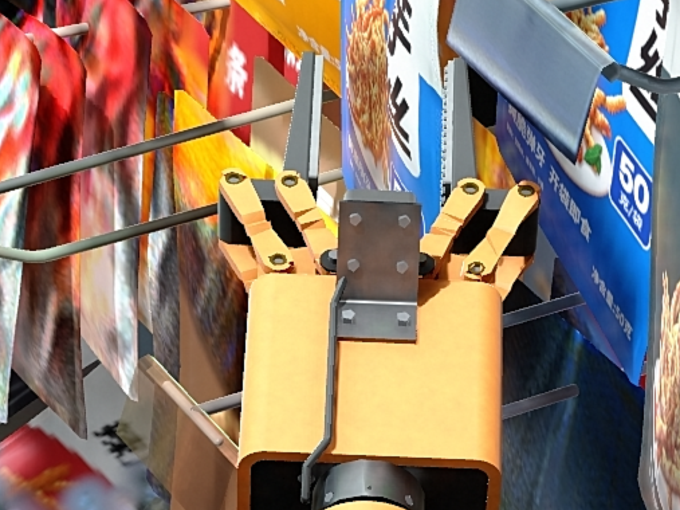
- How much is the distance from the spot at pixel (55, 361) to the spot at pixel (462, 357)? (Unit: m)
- 0.8 m
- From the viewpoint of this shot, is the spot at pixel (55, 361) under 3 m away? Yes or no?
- yes
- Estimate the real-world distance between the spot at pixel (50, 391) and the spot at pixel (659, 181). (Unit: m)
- 0.6 m
